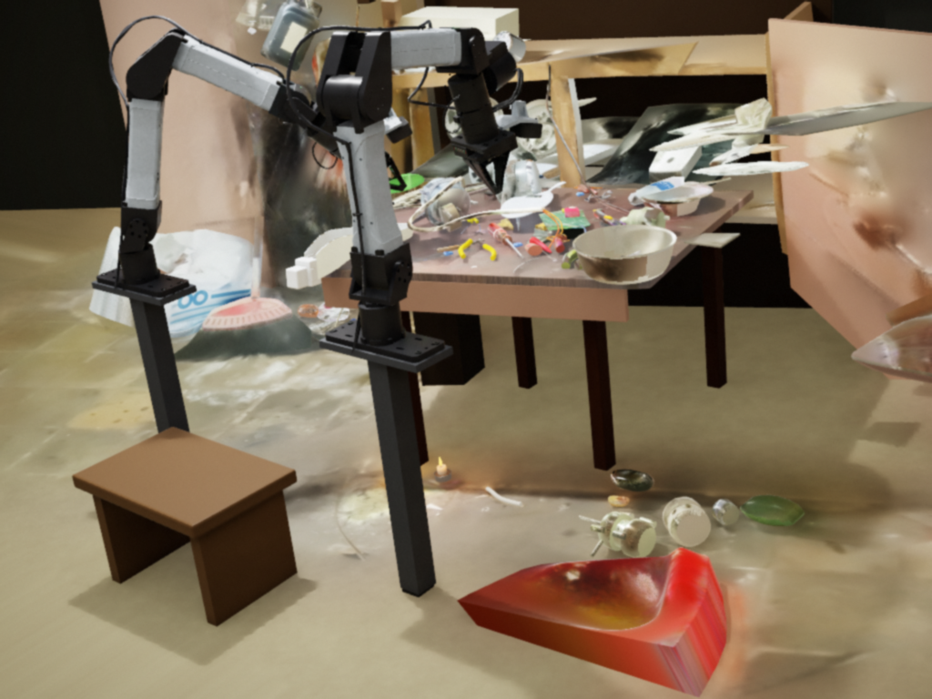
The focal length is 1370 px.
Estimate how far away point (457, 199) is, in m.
2.605
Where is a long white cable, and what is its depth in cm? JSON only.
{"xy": [409, 226], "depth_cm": 254.6}
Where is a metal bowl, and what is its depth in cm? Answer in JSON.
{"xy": [618, 268], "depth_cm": 219.7}
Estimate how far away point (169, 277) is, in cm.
246.9
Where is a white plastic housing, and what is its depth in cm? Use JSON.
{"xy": [329, 247], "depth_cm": 242.1}
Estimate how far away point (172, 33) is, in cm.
229.5
